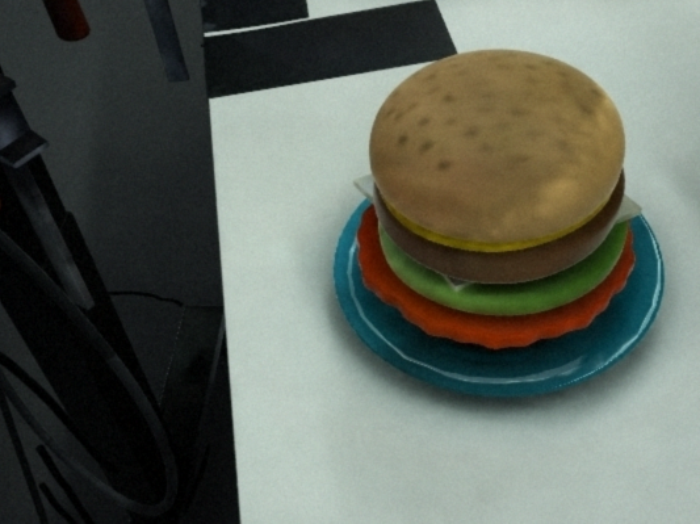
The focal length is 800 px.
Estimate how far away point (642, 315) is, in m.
0.223
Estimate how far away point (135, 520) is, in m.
0.964
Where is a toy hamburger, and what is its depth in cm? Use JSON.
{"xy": [508, 212], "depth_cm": 18.6}
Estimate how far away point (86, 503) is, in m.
1.090
